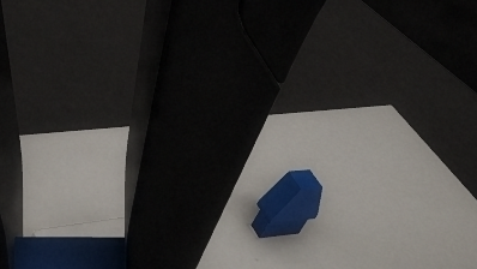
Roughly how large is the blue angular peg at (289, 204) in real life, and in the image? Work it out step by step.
Real size ≈ 3.0 cm
Opposite edges: (257, 235), (317, 180)
Size in the image = sqrt((317 - 257)^2 + (235 - 180)^2) = 81 px
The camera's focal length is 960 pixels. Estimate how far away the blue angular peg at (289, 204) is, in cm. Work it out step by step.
Depth = focal length * real size / size in the image = 960 * 3.0 / 81 = 35.6 cm
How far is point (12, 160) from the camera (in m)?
0.102
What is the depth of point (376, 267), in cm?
35.7
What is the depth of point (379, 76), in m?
0.483
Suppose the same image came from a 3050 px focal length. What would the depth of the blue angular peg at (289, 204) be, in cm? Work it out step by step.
Depth = focal length * real size / size in the image = 3050 * 3.0 / 81 = 113.0 cm
